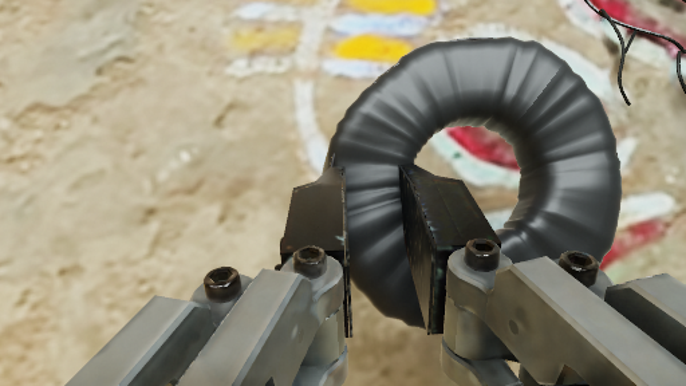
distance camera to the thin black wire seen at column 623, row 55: 18.0 cm
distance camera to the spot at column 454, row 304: 6.9 cm
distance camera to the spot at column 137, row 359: 4.4 cm
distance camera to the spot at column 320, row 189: 9.6 cm
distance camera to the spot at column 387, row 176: 11.5 cm
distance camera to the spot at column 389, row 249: 11.1 cm
